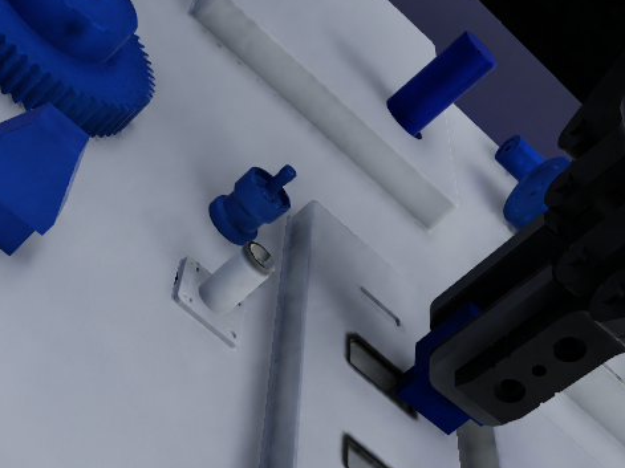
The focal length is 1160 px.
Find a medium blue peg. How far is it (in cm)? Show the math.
Location: (463, 70)
Endpoints: (397, 121), (484, 45)
Apparent size = sqrt((484 - 397)**2 + (121 - 45)**2) = 116 px
True size ~ 3.8 cm
Depth = focal length * true size / apparent size = 1160 * 3.8 / 116 = 38.0 cm
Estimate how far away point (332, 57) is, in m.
0.387
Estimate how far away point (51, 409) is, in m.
0.193
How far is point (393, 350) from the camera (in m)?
0.280
